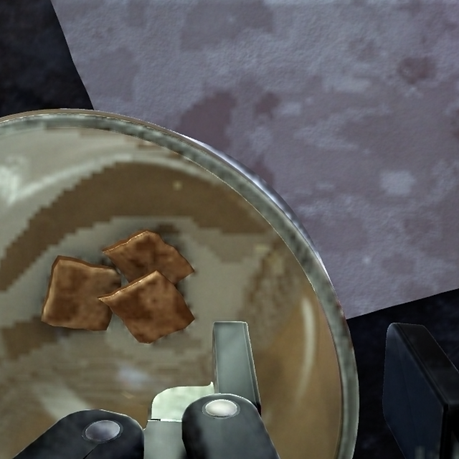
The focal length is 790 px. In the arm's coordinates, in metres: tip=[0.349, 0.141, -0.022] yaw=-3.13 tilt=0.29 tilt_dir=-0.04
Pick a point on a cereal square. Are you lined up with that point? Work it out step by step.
Cereal square: pixel (82, 312)
Where the gripper would land: (323, 339)
Gap right in the picture ≈ -0.070 m
Gap up in the picture ≈ -0.011 m, ignoring height (the point only appears above the landing spot because of the viewpoint)
Picture right, in the arm's axes = (cos(yaw), sin(yaw)) = (cos(-3.13), sin(-3.13)) = (-1.000, -0.012)
Picture up, in the arm's axes = (-sin(yaw), cos(yaw)) = (0.012, -1.000)
Move = gap right * picture right + gap up * picture up = -0.070 * (-1.000, -0.012) + (-0.011) * (0.012, -1.000) = (0.070, 0.012) m
Target = tip + move = (0.349, 0.141) + (0.070, 0.012) = (0.419, 0.153) m
Length of the move = sqrt(0.070^2 + 0.012^2) = 0.071 m
Lined up (within 0.02 m)? 0.071 >= 0.02, so no
